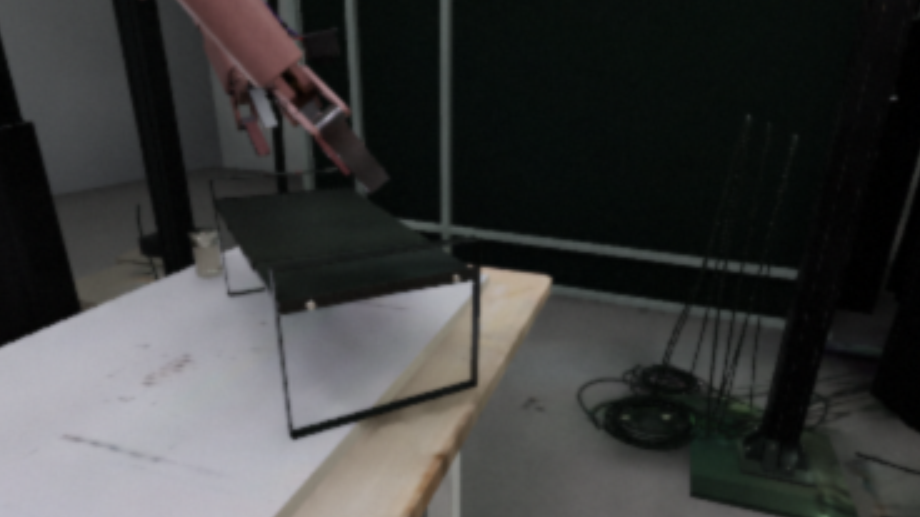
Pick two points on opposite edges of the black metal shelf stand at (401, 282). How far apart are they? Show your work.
Actual span ≈ 21.0 cm
Endpoints: (272, 305), (479, 269)
Span in the image = sqrt((479 - 272)^2 + (305 - 269)^2) = 210 px
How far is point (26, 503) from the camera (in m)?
0.49
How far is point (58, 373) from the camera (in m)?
0.69
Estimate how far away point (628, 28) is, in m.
2.18
